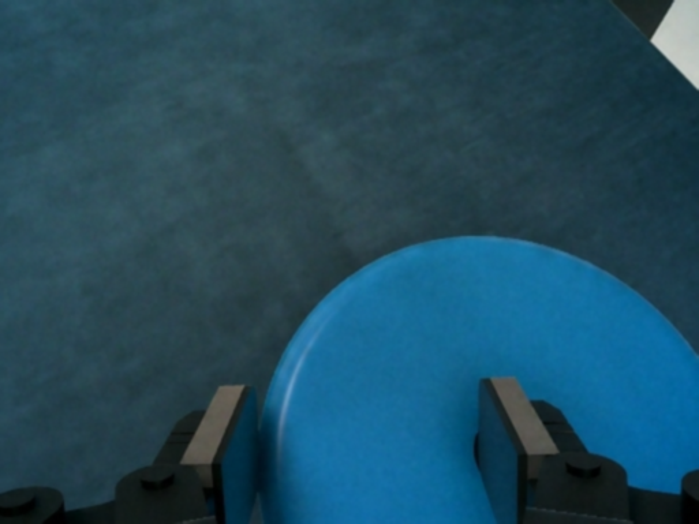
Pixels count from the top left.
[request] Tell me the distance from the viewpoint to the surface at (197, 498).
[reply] 10.4 cm.
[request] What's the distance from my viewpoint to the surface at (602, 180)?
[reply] 24.5 cm.
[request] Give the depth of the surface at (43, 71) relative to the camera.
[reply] 24.7 cm.
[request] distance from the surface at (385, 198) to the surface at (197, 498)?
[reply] 14.5 cm.
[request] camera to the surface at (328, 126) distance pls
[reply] 24.6 cm.
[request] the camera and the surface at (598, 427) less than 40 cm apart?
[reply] Yes.
